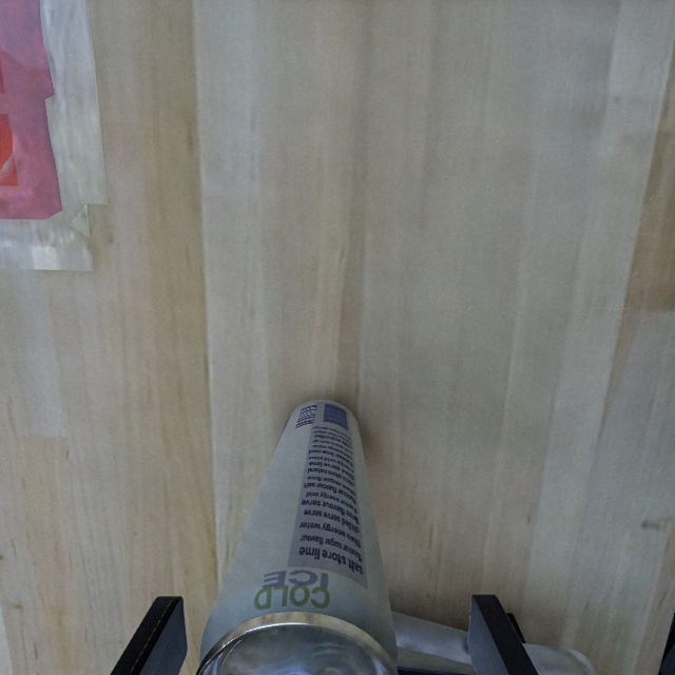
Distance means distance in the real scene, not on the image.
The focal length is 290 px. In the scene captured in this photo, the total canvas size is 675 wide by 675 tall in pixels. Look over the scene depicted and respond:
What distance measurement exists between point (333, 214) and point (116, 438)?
0.212m

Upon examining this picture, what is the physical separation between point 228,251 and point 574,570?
0.345 m

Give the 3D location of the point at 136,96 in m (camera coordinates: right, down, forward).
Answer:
(-0.116, -0.139, 0.165)

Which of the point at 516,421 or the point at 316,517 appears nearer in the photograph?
the point at 316,517

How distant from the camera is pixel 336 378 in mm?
194

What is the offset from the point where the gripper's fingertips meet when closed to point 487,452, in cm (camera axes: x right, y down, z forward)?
(10.8, -0.1, 10.5)

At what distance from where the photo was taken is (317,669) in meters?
0.068

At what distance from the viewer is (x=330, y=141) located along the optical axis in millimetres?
170

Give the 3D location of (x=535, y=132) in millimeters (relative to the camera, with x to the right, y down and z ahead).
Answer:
(118, -122, 170)

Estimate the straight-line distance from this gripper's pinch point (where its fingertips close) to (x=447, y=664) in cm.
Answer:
17.4

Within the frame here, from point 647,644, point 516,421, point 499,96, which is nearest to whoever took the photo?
point 499,96

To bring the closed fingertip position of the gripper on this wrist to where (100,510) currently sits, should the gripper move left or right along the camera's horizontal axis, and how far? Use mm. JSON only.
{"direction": "left", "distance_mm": 172}

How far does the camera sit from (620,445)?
204mm

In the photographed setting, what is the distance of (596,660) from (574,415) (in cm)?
21.9

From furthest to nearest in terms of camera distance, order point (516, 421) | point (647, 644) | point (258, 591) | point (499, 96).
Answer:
point (647, 644), point (516, 421), point (499, 96), point (258, 591)

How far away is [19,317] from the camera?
0.185 meters

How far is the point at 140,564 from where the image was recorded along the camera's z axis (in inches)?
8.50

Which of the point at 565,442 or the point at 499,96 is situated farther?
the point at 565,442

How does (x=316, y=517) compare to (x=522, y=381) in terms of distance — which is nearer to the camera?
(x=316, y=517)

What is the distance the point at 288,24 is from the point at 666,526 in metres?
0.423

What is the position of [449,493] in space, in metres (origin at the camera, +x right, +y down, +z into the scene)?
(0.082, 0.113, 0.208)

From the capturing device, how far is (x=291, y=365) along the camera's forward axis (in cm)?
19.2

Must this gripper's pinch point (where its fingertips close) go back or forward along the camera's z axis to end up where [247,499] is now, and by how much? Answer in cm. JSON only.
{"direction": "forward", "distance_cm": 10.9}

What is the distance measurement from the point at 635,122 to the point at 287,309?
0.237 m

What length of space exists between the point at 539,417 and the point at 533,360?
4.2 cm

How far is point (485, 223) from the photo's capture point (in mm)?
178

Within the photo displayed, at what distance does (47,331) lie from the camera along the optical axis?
0.613ft
